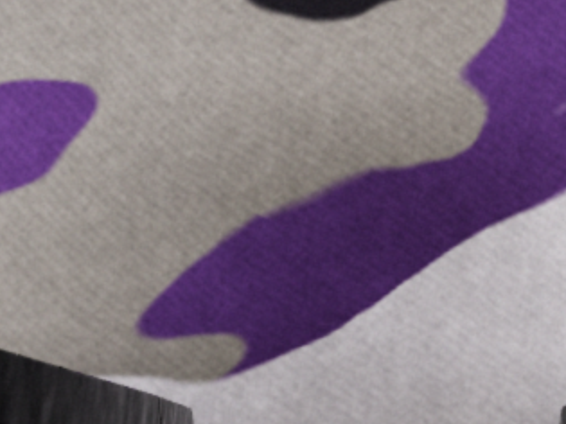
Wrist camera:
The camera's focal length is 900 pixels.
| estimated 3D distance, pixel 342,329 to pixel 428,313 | 1.4 cm |
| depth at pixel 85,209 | 13.6 cm |
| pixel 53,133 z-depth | 13.8 cm |
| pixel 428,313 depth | 14.0 cm |
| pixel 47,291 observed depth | 13.6 cm |
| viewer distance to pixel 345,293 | 13.9 cm |
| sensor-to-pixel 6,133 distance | 13.8 cm |
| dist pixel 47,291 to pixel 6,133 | 2.5 cm |
